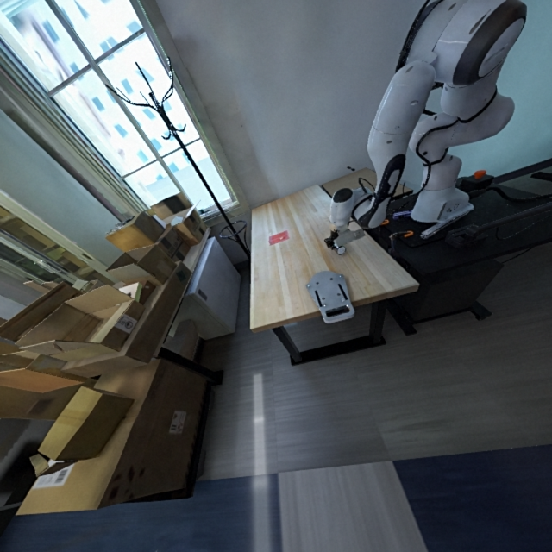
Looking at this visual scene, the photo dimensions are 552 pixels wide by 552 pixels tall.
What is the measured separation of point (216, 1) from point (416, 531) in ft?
9.71

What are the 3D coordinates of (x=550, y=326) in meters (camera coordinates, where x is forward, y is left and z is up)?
(0.994, -1.636, -0.300)

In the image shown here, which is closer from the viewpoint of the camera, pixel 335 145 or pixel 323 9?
pixel 323 9

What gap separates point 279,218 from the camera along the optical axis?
4.938 feet

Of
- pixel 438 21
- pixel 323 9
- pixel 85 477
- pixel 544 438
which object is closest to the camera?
pixel 438 21

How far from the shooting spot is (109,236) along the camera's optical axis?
1.31 meters

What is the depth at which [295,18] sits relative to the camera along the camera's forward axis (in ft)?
3.59

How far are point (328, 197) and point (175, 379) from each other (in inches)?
70.53

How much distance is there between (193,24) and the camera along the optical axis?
1080mm

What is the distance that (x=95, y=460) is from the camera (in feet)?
2.41

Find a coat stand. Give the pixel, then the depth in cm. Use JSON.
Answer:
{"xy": [160, 109], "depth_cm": 113.2}

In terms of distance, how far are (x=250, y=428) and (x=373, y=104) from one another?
8.785 ft

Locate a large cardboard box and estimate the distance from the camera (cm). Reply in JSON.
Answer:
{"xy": [170, 450], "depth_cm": 91.0}

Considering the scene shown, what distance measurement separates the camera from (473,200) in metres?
0.84

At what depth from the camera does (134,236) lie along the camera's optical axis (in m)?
1.34

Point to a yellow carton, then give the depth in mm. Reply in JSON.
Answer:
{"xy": [83, 417], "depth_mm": 713}

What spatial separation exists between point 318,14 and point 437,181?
1.44 m

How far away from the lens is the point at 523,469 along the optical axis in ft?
2.37

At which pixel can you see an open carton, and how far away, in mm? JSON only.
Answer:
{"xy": [107, 331], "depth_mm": 782}

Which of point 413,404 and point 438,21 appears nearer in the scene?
point 438,21

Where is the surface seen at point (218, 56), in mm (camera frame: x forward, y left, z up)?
(1172, 403, 1542)
